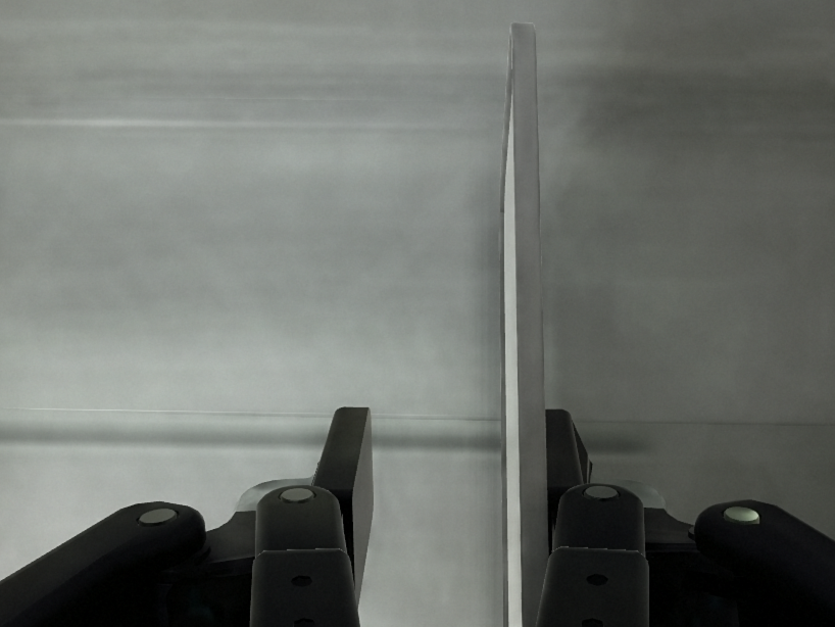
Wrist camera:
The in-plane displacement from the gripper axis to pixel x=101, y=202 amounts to 9 cm to the left and 4 cm up.
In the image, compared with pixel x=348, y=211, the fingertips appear lower.
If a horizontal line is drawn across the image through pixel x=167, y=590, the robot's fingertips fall above it.
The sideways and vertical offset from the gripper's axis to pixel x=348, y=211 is 3 cm to the left and 3 cm up.
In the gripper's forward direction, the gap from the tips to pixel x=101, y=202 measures 9 cm.
